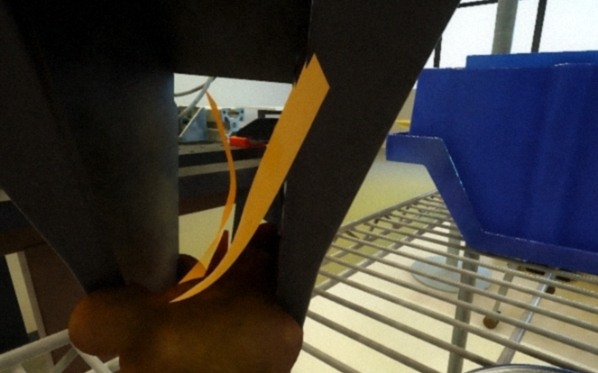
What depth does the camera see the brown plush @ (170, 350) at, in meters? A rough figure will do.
About 0.06 metres.
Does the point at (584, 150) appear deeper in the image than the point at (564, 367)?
yep
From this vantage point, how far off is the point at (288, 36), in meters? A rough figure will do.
0.09 metres from the camera.
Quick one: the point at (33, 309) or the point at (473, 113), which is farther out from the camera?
The point at (33, 309), it's more distant.
